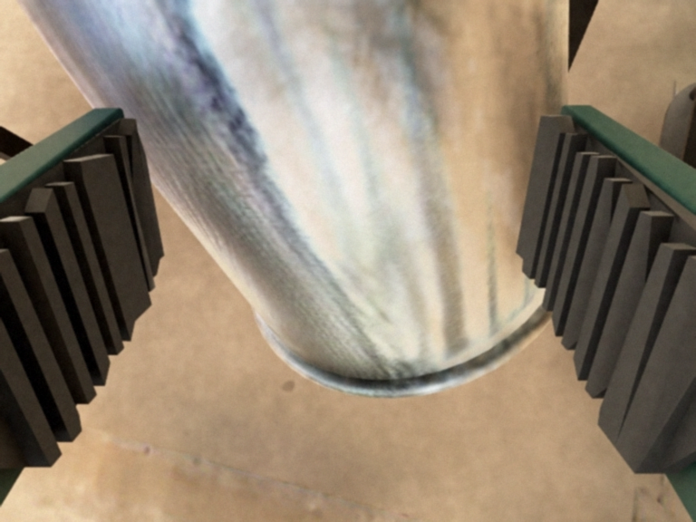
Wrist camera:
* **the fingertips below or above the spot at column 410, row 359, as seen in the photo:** Above.
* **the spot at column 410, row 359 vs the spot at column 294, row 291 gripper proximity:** The spot at column 294, row 291.
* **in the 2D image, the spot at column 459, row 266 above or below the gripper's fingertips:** Below.
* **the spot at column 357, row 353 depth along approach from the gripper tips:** 2 cm.
